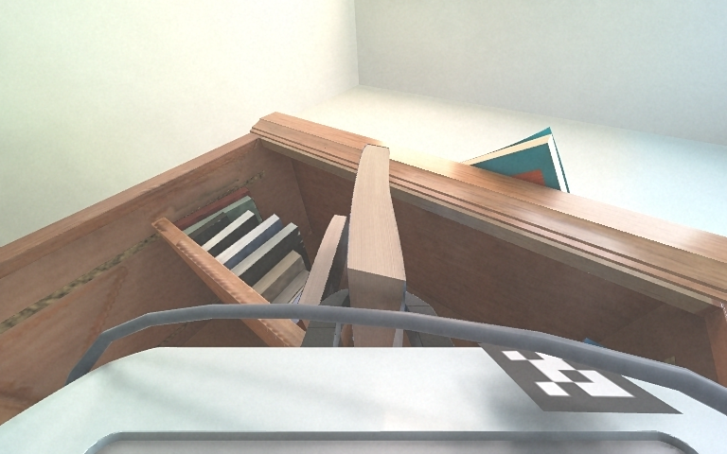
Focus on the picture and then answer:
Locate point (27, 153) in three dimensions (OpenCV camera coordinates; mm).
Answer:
(-1196, -262, 882)

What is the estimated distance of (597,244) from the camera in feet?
0.886

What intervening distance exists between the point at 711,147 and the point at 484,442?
6.637ft

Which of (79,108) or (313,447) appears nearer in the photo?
(313,447)

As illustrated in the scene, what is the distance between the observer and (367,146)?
0.233m

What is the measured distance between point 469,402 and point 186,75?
158.2 cm

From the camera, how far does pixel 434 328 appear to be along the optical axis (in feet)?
0.203

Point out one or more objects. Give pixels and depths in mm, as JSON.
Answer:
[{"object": "paperback book", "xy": [519, 157], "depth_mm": 334}, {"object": "dark red book", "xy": [240, 194], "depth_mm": 515}]

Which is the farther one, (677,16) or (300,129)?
(677,16)

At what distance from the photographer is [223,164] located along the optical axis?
479 mm

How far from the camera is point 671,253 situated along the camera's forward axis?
253 millimetres

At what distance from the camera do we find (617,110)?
1322 millimetres

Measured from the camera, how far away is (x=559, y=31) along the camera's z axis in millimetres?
1275

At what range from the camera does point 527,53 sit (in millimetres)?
1396

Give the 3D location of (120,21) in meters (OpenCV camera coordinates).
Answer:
(-0.919, -0.779, 0.936)

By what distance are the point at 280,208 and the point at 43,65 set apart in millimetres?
1007

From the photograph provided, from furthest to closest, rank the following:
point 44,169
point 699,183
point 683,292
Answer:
1. point 699,183
2. point 44,169
3. point 683,292

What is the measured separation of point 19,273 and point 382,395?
1.754 ft
